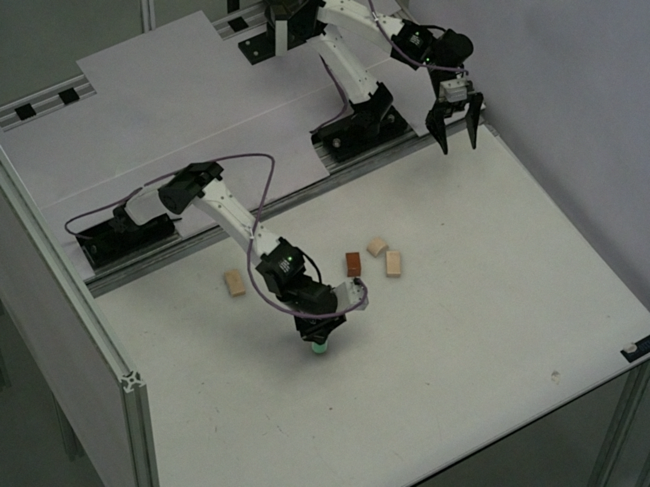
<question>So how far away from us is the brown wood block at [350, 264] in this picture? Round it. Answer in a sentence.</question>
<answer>The depth is 3.2 m.</answer>
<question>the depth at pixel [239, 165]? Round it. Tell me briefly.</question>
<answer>About 3.4 m.</answer>
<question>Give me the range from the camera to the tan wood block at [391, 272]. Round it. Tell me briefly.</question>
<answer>Depth: 3.2 m.</answer>
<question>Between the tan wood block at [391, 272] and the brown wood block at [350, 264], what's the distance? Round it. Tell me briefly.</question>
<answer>Estimated: 0.1 m.</answer>
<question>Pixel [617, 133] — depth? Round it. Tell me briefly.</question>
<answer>Depth: 3.1 m.</answer>
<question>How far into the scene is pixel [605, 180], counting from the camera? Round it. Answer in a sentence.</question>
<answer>The depth is 3.2 m.</answer>
